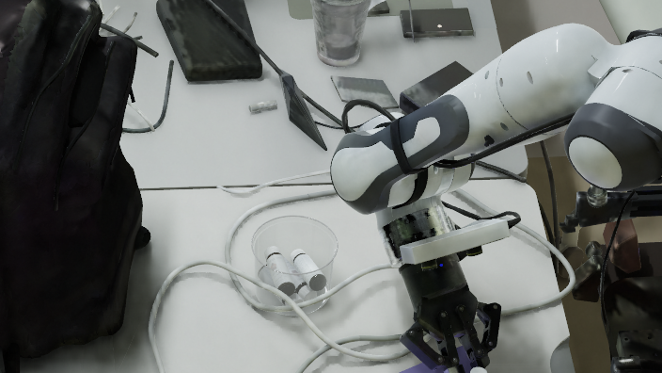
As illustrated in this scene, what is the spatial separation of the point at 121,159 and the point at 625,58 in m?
0.758

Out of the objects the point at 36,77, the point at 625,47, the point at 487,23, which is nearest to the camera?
the point at 625,47

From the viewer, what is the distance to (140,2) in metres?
3.682

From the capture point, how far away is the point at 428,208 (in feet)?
9.892

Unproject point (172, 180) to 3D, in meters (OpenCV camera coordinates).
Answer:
(-0.217, -0.008, 3.374)

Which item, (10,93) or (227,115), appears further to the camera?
(227,115)

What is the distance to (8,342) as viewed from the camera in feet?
10.048

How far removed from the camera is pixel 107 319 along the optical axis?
10.203ft

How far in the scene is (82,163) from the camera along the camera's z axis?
2.891 m

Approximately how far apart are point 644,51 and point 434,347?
0.634 m

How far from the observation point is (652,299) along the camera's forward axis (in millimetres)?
3217

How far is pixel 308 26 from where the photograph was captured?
365.2 cm

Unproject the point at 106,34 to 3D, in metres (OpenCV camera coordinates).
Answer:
(-0.329, -0.223, 3.619)

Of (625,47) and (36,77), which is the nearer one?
(625,47)

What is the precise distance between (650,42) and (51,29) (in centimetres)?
72.1

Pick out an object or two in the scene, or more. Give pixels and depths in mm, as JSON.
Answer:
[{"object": "flat dark grey box", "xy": [455, 21], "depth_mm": 3655}, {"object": "take away cup", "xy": [343, 24], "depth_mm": 3513}, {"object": "white cables", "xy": [332, 344], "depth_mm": 3102}]

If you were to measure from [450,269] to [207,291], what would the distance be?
36.9 cm

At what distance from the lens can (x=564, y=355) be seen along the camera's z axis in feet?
10.348
